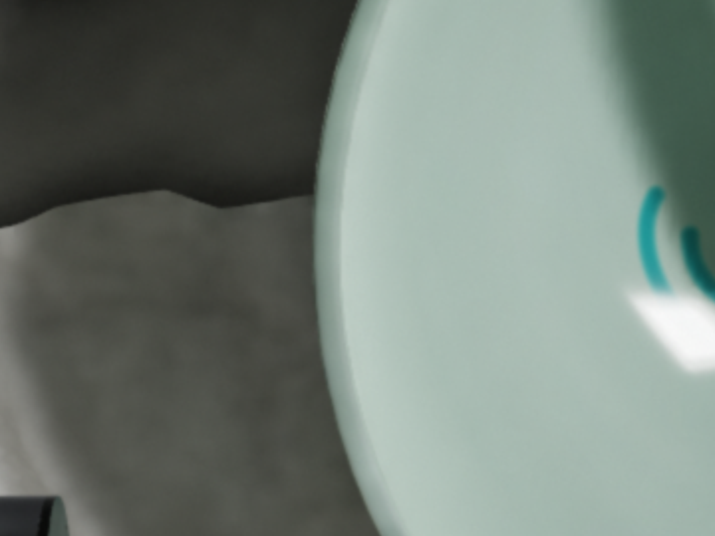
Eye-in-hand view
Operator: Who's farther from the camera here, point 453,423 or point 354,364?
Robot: point 453,423
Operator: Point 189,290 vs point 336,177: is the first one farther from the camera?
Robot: Yes.
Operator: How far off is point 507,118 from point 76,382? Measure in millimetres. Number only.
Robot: 69
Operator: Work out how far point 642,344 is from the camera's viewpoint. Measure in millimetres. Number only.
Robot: 310
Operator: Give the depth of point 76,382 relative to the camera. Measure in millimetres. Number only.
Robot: 297
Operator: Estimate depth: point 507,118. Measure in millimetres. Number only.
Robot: 298
